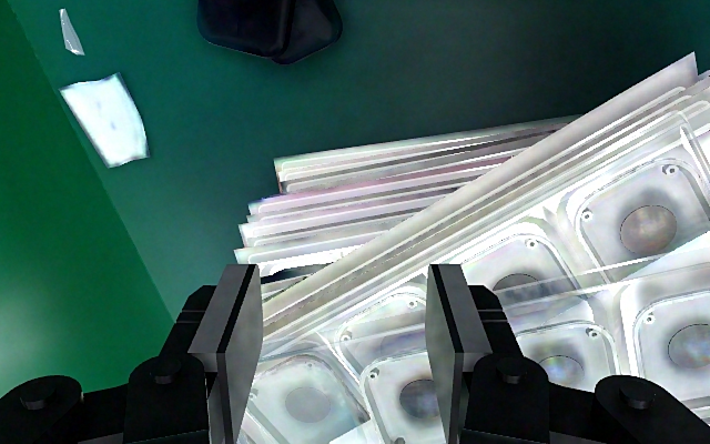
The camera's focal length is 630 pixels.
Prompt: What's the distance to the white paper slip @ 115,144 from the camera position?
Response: ~13.3 inches

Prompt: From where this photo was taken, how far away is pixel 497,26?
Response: ~12.4 inches

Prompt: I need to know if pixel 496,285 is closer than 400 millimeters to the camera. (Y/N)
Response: Y

